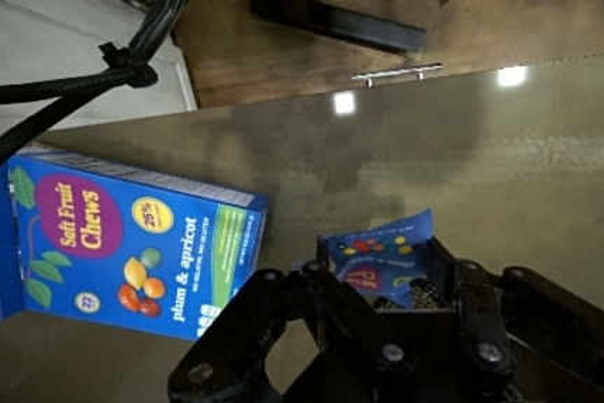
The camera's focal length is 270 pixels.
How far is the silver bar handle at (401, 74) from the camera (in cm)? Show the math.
True size ≈ 13.2 cm
Edges: (352, 81), (442, 69)
Size in pixels = √((442 - 352)² + (81 - 69)²) = 91 px
Distance from the camera = focal length · true size / size in pixels = 270 · 13.2 / 91 = 39.2 cm
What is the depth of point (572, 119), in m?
0.301
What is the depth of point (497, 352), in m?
0.069
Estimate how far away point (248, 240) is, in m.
0.266
